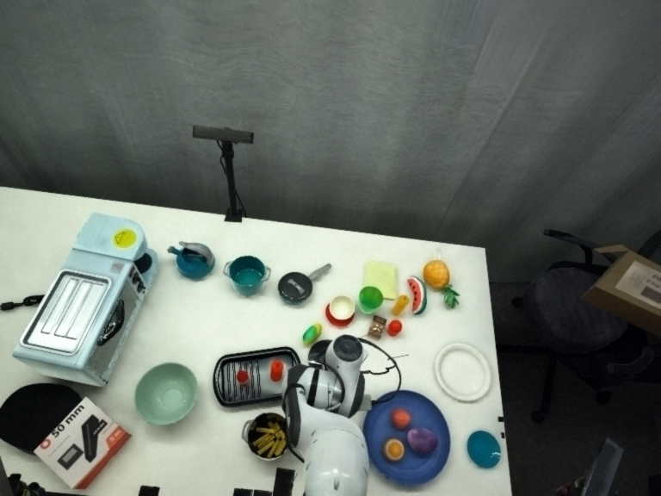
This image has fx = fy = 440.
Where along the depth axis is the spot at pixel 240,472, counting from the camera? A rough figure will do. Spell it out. Four feet
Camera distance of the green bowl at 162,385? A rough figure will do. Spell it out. Four feet
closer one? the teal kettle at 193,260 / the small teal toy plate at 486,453 The small teal toy plate
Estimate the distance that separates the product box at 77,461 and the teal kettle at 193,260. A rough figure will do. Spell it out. Two feet
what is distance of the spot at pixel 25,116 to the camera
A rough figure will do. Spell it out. Five feet
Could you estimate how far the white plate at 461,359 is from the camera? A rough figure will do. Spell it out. Five feet
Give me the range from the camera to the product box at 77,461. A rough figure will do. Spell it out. Four feet
